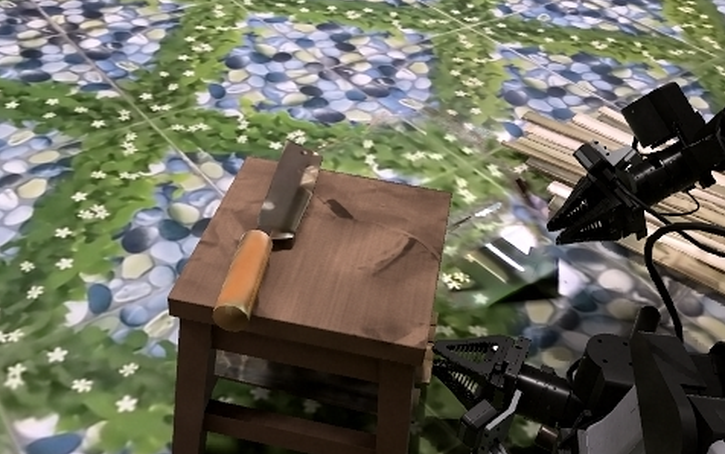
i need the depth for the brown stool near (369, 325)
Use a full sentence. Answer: The estimated depth of the brown stool near (369, 325) from the camera is 665 millimeters.
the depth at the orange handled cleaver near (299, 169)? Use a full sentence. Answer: The scene depth at the orange handled cleaver near (299, 169) is 835 millimeters.
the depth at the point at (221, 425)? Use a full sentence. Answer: The point at (221, 425) lies at roughly 781 millimeters from the camera.
